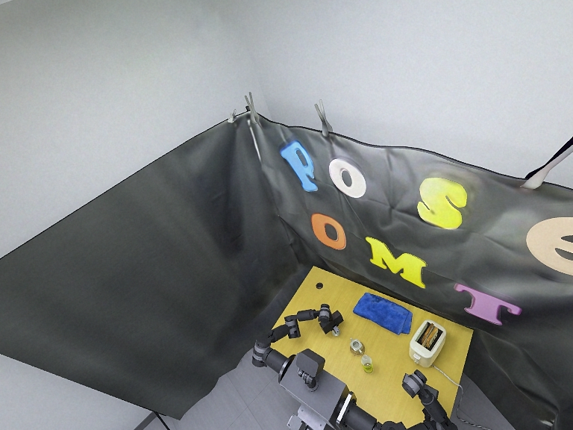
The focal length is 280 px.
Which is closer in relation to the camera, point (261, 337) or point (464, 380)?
point (261, 337)

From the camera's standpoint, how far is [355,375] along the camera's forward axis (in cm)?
178.2

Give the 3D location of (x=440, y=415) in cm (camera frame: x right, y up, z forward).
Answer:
(67.7, -88.0, 123.3)

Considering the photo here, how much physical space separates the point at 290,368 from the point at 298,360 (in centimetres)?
19.9

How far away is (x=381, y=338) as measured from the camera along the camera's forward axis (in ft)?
6.205

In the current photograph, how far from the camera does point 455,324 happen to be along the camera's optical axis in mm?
1823

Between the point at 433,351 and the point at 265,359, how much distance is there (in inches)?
37.77

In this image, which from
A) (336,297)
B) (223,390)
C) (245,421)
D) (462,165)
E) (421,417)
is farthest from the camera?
(223,390)

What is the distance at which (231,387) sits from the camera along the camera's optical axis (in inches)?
105.25

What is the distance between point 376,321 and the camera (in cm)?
195.6

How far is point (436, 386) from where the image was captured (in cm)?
162.6

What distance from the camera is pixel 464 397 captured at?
213.4cm

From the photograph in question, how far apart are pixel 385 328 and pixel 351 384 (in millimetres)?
426

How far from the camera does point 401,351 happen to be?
180.1 centimetres

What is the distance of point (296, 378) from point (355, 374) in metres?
0.581

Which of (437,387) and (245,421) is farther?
(245,421)

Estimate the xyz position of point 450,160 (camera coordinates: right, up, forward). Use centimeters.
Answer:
(58.4, 19.3, 100.1)
